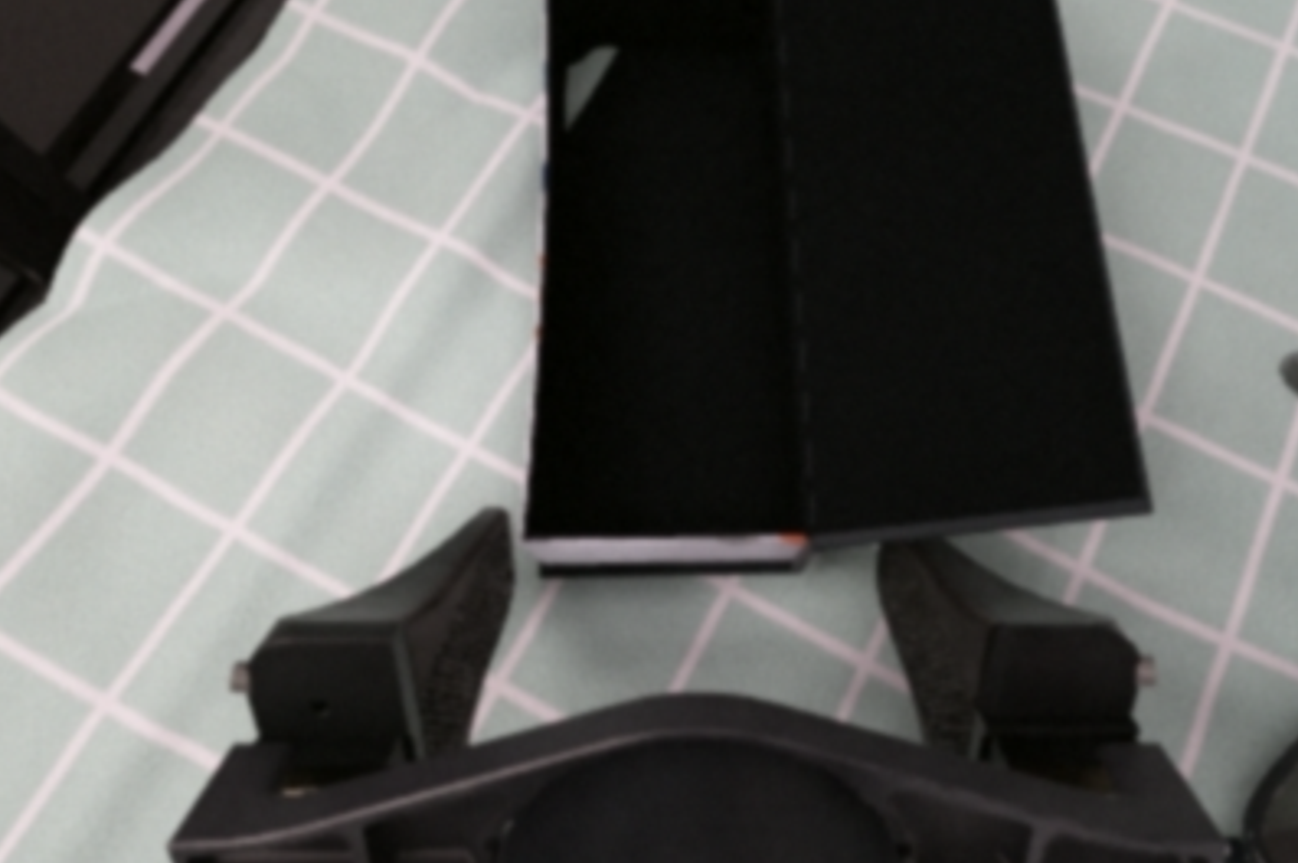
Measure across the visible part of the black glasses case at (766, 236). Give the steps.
True size ≈ 13.4 cm
Edge pixels: (539, 279), (1091, 175)
Apparent size = √((1091 − 539)² + (279 − 175)²) = 562 px
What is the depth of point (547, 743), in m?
0.110
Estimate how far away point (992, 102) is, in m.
0.189
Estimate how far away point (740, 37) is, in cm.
25.7
